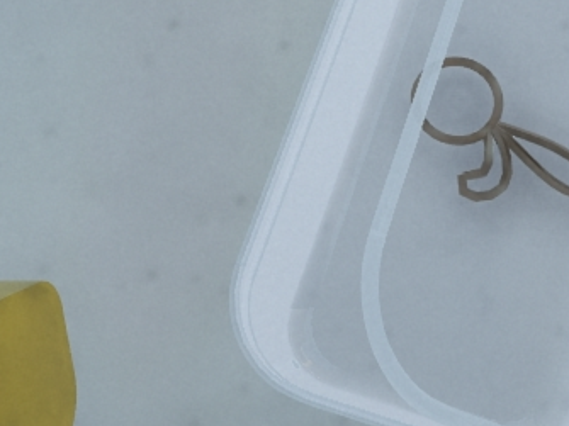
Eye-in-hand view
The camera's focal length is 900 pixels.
Prompt: What is the direct line distance between point (48,406) and point (0,325)? (in inches)
Response: 0.5 inches

Prompt: Does point (527,162) fall at a range of less than 5.4 inches from the camera?
Response: Nope

Prompt: What is the distance between the camera and point (56,313)? (in inches)
Response: 3.2 inches

Prompt: What's the depth of point (63,369) in this frame? (in inches)
Response: 3.2 inches

Prompt: What's the z-distance of point (48,406) from the camera? (in inches)
Response: 3.1 inches

